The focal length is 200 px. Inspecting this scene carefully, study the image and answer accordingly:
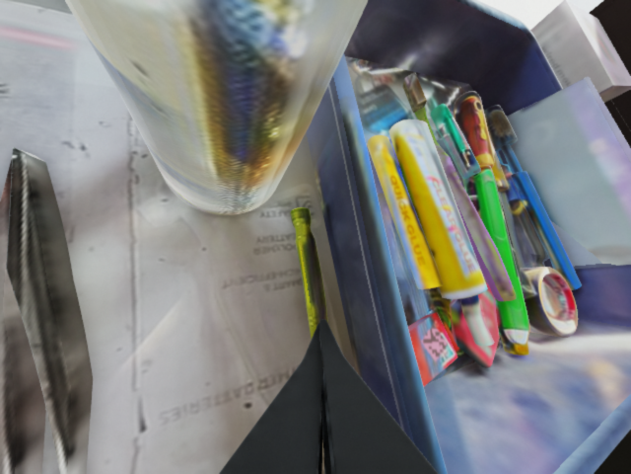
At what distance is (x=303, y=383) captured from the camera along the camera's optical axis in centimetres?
6.0

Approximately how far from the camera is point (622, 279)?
0.16 metres

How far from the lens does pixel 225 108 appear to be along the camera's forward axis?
2.00 inches

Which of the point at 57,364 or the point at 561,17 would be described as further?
the point at 561,17

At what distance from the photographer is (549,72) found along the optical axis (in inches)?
7.06

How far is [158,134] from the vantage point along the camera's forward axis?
0.215ft

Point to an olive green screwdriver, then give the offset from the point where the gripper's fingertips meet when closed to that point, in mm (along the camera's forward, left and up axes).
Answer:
(311, 296), offset (7, 6, 16)

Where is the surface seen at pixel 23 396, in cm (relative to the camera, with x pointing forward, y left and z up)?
(7.5, 11.1, -6.1)

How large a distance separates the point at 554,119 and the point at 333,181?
0.750ft

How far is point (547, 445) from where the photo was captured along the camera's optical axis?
0.278 ft

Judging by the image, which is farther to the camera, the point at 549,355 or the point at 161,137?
the point at 549,355

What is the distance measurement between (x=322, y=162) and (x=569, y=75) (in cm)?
32.3

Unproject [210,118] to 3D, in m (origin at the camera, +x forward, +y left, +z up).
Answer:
(0.054, 0.029, 0.032)

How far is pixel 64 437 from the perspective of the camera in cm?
7.5

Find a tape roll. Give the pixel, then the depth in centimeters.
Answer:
[556, 316], 17.2 centimeters

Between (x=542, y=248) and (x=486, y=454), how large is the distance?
0.626 ft

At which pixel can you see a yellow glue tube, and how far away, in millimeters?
(416, 240), 124 millimeters

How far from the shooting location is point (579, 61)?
21.4 centimetres

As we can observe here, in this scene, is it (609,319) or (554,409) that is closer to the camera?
(554,409)

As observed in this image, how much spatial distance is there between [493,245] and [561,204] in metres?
0.11
